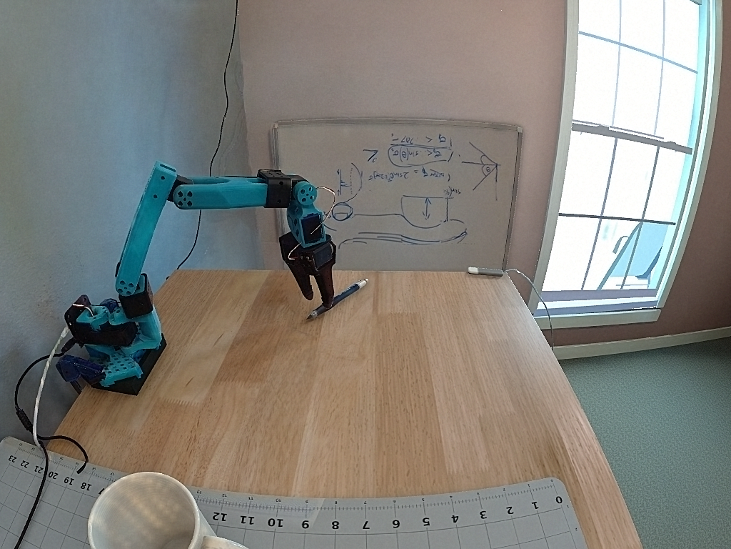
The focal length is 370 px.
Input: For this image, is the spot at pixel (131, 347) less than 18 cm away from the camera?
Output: no
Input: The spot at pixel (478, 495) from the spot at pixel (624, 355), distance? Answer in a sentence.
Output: The Euclidean distance from the spot at pixel (478, 495) to the spot at pixel (624, 355) measures 191.8 cm.
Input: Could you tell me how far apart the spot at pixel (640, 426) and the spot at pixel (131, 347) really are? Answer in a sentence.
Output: A string stretched from the spot at pixel (640, 426) to the spot at pixel (131, 347) would measure 183.6 cm.
